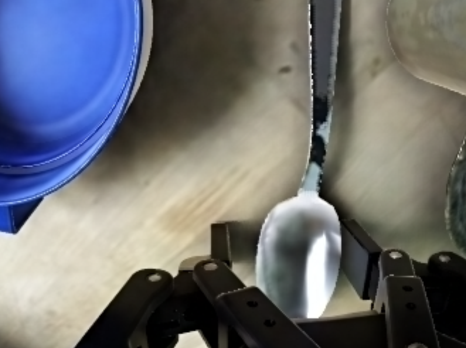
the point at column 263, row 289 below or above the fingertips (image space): below
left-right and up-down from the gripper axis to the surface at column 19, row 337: left: 6 inches; down: 3 inches
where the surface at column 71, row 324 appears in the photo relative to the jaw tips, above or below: below
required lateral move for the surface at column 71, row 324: left
